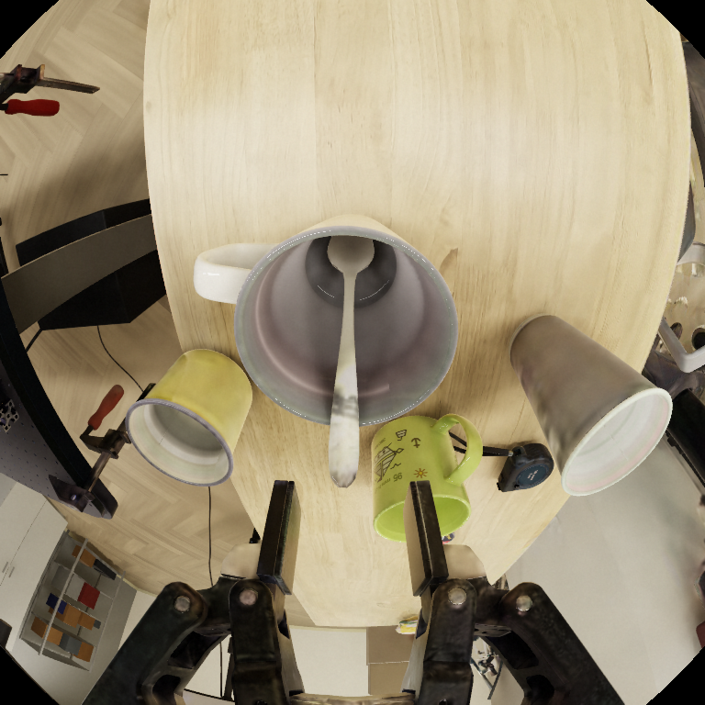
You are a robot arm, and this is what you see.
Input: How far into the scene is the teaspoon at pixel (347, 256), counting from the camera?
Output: approx. 18.9 cm
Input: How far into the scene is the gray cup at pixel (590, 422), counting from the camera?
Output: approx. 13.5 cm
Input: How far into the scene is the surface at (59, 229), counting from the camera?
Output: approx. 43.6 cm
